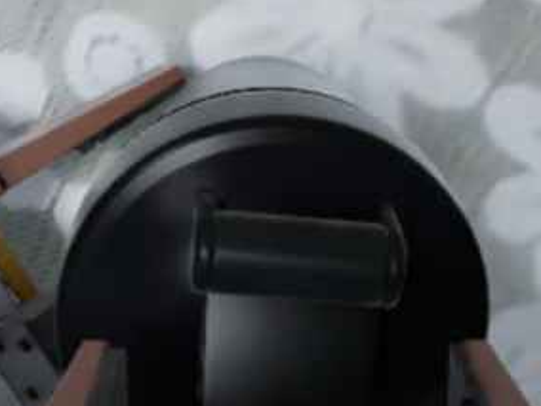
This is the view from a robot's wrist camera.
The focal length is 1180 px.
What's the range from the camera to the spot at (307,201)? 0.226m
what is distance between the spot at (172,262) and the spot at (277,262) 0.026m
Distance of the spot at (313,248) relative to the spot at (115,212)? 0.043m
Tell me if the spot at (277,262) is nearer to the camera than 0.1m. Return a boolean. false
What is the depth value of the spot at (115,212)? 0.230m
